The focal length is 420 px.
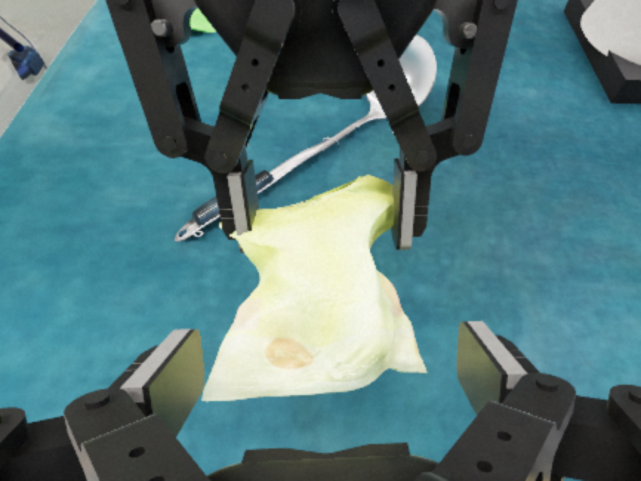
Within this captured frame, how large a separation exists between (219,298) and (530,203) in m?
0.26

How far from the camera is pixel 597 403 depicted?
91mm

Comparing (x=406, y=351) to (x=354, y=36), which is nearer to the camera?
(x=354, y=36)

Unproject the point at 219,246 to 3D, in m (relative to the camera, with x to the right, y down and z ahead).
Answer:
(-0.073, 0.005, 0.322)

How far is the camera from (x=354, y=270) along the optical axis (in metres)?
0.16

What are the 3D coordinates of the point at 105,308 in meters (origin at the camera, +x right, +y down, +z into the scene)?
(-0.142, 0.047, 0.298)

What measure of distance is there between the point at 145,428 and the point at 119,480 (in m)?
0.01

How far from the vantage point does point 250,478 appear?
71 millimetres

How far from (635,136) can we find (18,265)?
0.52 meters

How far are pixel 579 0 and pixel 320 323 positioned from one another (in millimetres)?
516

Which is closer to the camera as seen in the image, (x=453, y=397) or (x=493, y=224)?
(x=453, y=397)

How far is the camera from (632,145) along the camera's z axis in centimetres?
36.4

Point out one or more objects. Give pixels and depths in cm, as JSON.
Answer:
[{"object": "pale yellow-green packet", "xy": [313, 315], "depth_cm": 15.5}]

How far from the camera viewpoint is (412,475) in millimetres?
69

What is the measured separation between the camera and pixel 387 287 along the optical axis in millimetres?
180

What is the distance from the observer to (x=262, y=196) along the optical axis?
348 millimetres

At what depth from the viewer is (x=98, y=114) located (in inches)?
16.21

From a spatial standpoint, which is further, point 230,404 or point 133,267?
point 133,267
